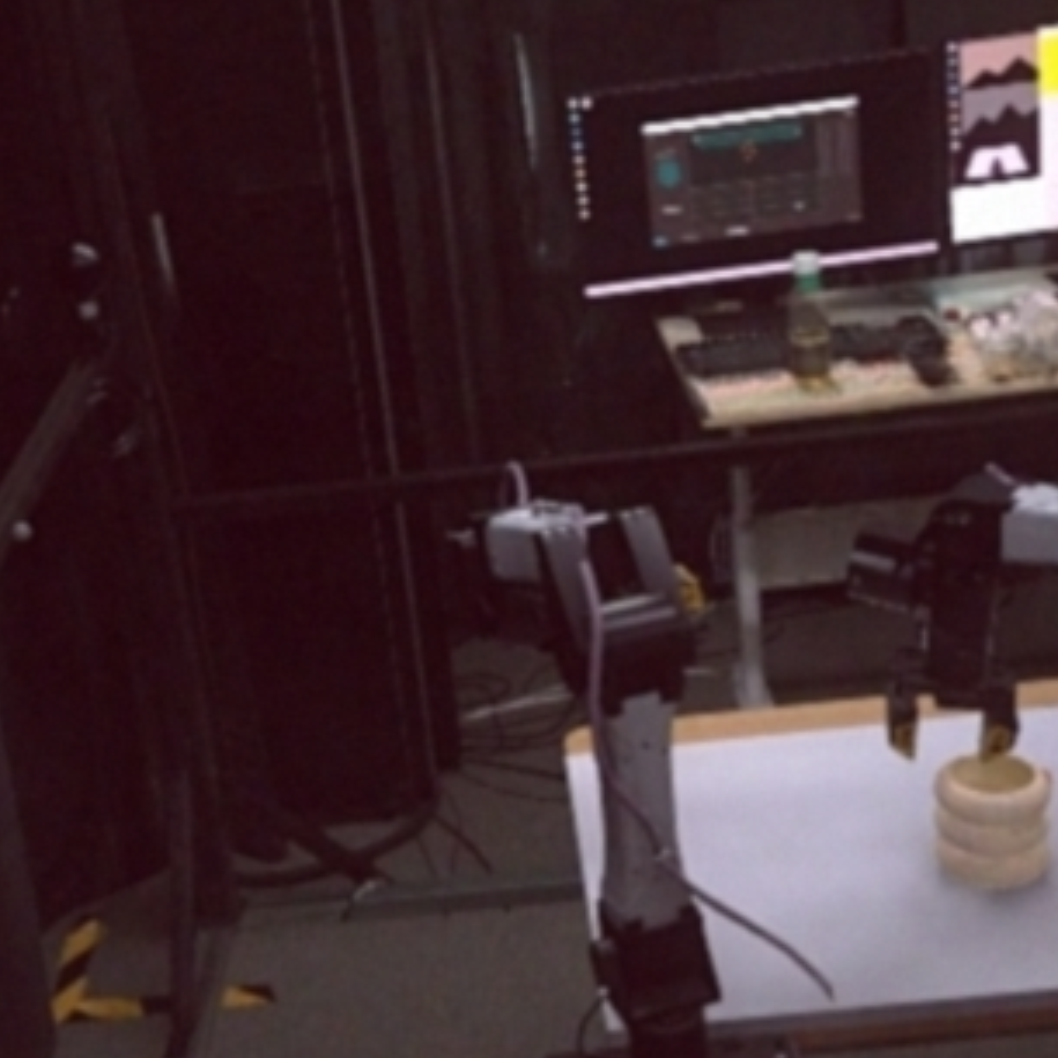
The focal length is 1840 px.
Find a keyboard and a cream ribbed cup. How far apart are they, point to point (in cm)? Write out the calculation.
Keyboard: at (695, 355), depth: about 304.0 cm
Cream ribbed cup: at (997, 823), depth: about 167.9 cm
Gap in the image plane: about 55.7 cm
Depth gap = 304.0 - 167.9 = 136.1 cm
Distance = sqrt(gap in the image plane^2 + depth gap^2) = sqrt(55.7^2 + 136.1^2) = 147.1 cm
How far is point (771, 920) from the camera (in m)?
1.704
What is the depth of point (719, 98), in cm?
305.8
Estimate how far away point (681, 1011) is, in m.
1.436
